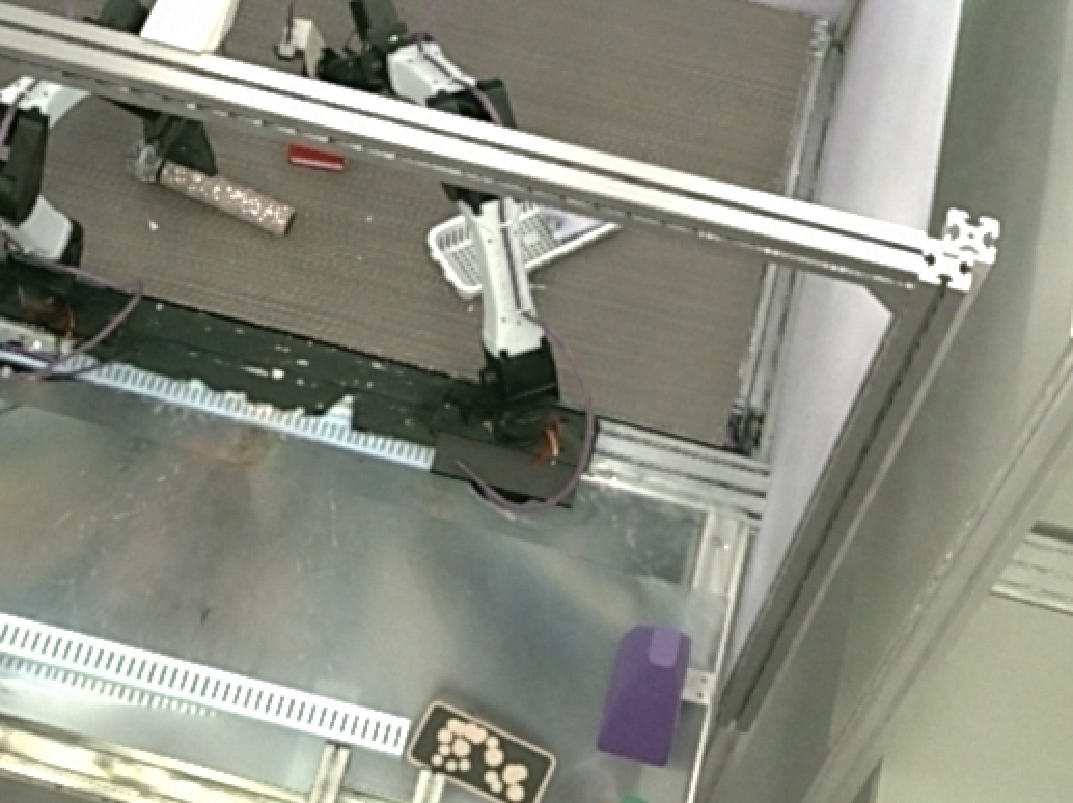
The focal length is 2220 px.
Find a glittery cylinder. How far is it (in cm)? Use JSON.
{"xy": [252, 206], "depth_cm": 284.8}
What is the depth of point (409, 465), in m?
2.705
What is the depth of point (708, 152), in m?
3.014
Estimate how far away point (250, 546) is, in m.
2.626
